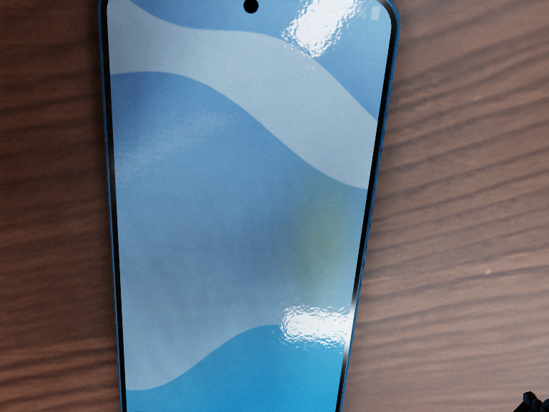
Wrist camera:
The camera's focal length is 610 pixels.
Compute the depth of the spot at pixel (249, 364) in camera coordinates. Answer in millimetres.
199 mm
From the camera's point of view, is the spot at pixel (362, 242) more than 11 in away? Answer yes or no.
no
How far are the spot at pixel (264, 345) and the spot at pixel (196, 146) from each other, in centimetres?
7.0 cm
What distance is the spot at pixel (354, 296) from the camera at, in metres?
0.188 m
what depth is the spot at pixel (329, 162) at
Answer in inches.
6.6 in
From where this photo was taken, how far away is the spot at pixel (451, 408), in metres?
0.219 m
